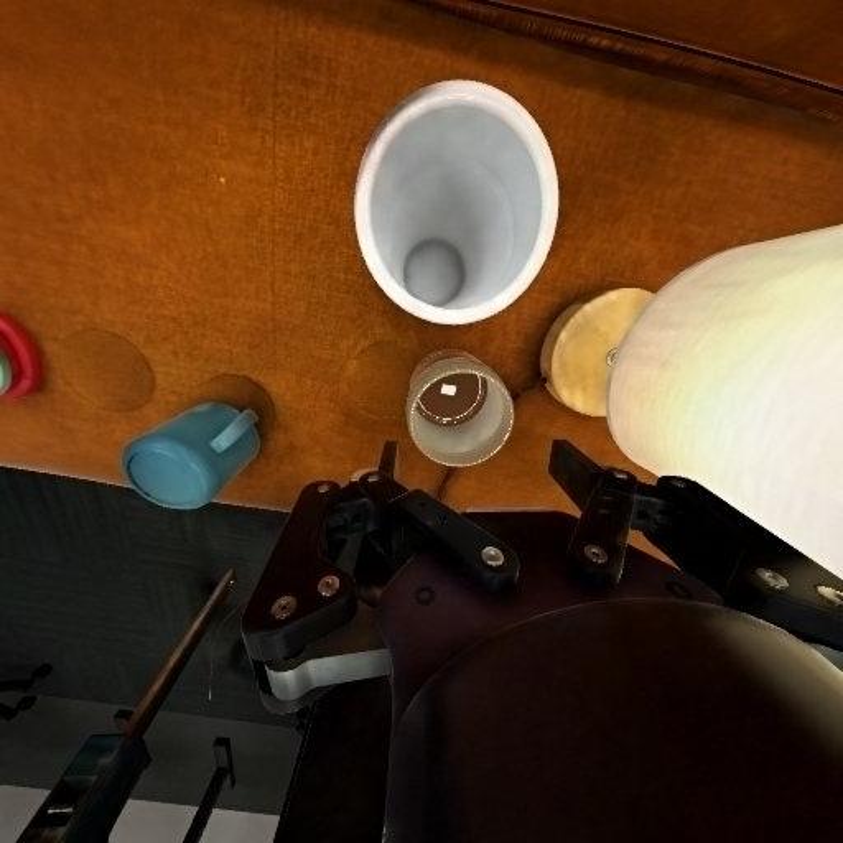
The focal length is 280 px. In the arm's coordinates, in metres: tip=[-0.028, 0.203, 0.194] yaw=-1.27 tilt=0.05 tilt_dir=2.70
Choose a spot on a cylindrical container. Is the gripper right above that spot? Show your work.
Cylindrical container: pixel (466, 391)
Going straight down, the gripper lands at: (452, 386)
Gap right in the image ≈ 0.016 m
Gap up in the image ≈ -0.006 m
Image right, in the arm's axes = (cos(yaw), sin(yaw)) = (cos(-1.27), sin(-1.27)) = (0.296, -0.955)
Image up, in the arm's axes = (-sin(yaw), cos(yaw)) = (0.955, 0.296)
Move = gap right * image right + gap up * image up = 0.016 * (0.296, -0.955) + (-0.006) * (0.955, 0.296) = (-0.001, -0.017) m
Target = tip + move = (-0.028, 0.203) + (-0.001, -0.017) = (-0.029, 0.186) m
Distance to move = sqrt((-0.001)^2 + (-0.017)^2) = 0.017 m
Lined up (within 0.02 m)? 0.017 < 0.02, so yes
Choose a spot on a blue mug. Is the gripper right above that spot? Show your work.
Blue mug: pixel (188, 455)
Going straight down, the gripper lands at: (452, 386)
Gap right in the image ≈ -0.234 m
Gap up in the image ≈ -0.040 m
Image right, in the arm's axes = (cos(yaw), sin(yaw)) = (cos(-1.27), sin(-1.27)) = (0.296, -0.955)
Image up, in the arm's axes = (-sin(yaw), cos(yaw)) = (0.955, 0.296)
Move = gap right * image right + gap up * image up = -0.234 * (0.296, -0.955) + (-0.040) * (0.955, 0.296) = (-0.107, 0.212) m
Target = tip + move = (-0.028, 0.203) + (-0.107, 0.212) = (-0.135, 0.415) m
Distance to move = sqrt((-0.107)^2 + 0.212^2) = 0.237 m
Lined up (within 0.02 m)? 0.237 >= 0.02, so no
